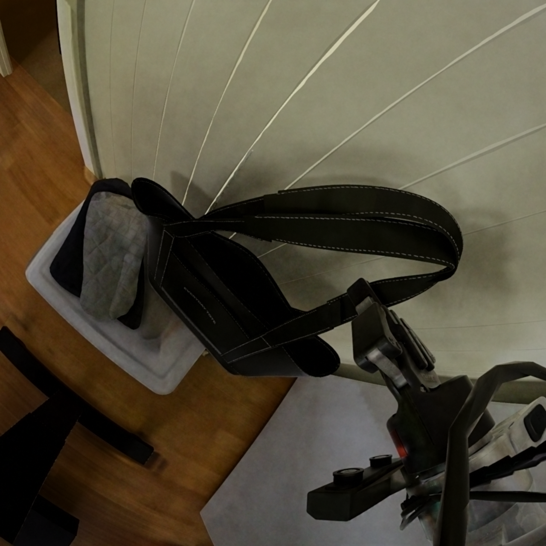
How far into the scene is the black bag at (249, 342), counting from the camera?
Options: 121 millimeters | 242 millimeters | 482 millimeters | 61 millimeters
482 millimeters
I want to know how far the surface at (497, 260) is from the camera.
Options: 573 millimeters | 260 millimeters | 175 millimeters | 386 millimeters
260 millimeters
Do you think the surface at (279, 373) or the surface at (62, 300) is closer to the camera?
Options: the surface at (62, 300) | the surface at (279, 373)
the surface at (279, 373)
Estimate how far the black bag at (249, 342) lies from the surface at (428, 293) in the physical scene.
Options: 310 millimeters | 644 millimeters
310 millimeters
